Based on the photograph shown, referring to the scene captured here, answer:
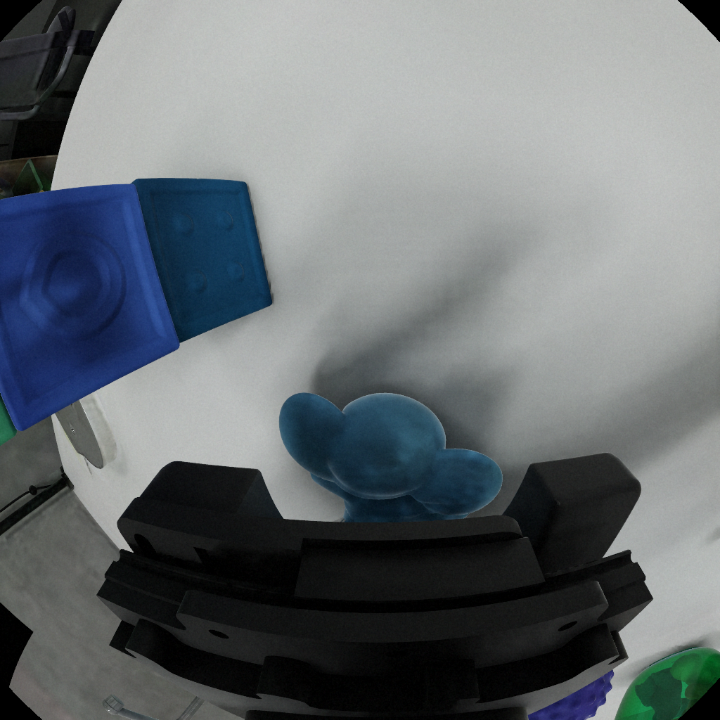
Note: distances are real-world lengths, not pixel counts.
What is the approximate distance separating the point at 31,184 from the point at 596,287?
5.763ft

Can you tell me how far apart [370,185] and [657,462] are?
15.9 centimetres

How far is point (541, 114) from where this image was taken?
7.2 centimetres

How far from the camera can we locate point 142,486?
28.7 cm

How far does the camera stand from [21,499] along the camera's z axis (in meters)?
0.471

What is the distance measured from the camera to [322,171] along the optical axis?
106 mm

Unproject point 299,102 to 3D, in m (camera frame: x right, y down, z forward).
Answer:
(-0.023, -0.098, 0.098)

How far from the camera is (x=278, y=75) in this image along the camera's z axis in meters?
0.095

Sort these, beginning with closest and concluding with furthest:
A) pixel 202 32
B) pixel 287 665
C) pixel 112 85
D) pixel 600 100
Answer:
pixel 287 665 < pixel 600 100 < pixel 202 32 < pixel 112 85

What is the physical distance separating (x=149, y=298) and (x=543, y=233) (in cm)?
11.9

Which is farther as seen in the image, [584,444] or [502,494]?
[502,494]

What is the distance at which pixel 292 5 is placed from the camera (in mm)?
79

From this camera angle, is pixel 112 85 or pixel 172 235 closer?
pixel 172 235

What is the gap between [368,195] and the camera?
0.104 m

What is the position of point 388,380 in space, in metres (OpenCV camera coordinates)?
(0.011, 0.008, 0.128)

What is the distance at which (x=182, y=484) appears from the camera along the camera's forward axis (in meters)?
0.046

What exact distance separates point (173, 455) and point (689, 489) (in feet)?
1.070
